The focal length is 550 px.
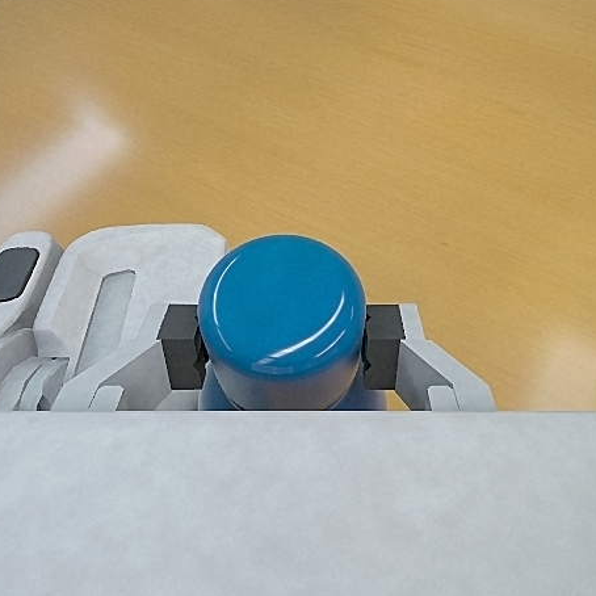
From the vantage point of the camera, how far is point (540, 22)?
620 millimetres

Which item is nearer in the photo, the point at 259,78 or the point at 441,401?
the point at 441,401

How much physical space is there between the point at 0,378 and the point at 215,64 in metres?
0.485

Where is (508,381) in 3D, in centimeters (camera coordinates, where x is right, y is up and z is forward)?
(15.0, -5.9, 38.6)

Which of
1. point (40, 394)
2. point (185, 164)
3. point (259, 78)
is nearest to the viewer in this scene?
point (40, 394)

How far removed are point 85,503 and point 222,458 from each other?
0.022 metres

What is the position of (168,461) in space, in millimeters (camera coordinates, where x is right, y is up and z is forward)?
(-22, -28, 96)

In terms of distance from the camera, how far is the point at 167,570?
82mm

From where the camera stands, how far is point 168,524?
8.8 cm

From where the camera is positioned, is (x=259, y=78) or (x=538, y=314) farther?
(x=259, y=78)

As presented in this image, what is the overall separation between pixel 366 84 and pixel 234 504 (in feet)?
1.824

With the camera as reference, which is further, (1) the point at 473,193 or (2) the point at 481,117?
(2) the point at 481,117

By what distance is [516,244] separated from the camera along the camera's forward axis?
450mm

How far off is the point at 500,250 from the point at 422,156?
0.125m

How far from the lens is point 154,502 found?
0.091 m

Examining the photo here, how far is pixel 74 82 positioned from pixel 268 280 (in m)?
0.568

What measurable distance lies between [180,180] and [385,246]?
20.1 centimetres

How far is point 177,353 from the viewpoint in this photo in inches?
5.52

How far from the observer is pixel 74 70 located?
0.608 m

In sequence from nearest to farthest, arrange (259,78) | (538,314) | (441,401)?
(441,401) < (538,314) < (259,78)

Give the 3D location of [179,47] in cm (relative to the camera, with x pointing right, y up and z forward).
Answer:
(-13.7, 28.9, 62.3)

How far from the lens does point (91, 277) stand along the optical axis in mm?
253

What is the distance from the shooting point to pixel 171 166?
1.702 ft
